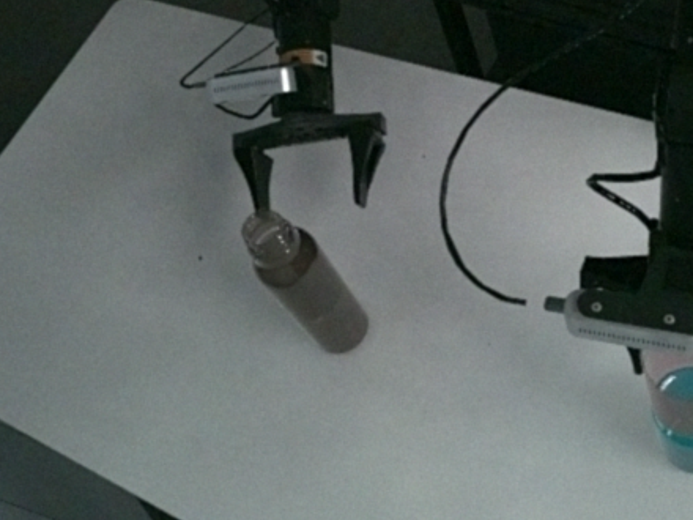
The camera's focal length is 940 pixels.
The camera depth at the brown bottle @ (268, 232) is 90 centimetres.
Seen from the camera, of the surface at (211, 367) and the surface at (668, 279) the further one is the surface at (211, 367).
The surface at (205, 333) and the surface at (446, 479) sit about 33 centimetres from each other.
A string stretched from the brown bottle @ (268, 232) to the surface at (211, 367) would measure 23 centimetres.
The distance from the camera to the surface at (133, 435) comes out to 105 centimetres.
Of the surface at (205, 333) and the surface at (446, 479), the one nearer the lens is the surface at (446, 479).
